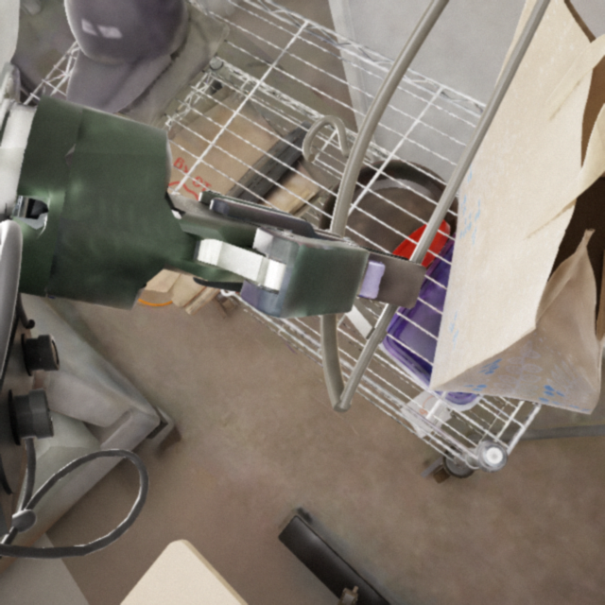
Input: The gray clothes hanger near column 344, row 197 and the wire rack near column 224, row 77: which is further from the camera?
Output: wire rack
Input: Please compute the straight-line distance between the gray clothes hanger near column 344, row 197 and point column 521, row 97. (Unit: mm) Digits only.
Output: 271
Input: Estimate depth: point column 252, row 419. (Unit: mm) Digits only.
Output: 1762
Input: What's the distance to point column 349, row 446 from the camera position? (Unit: mm) Digits only.
Output: 1678
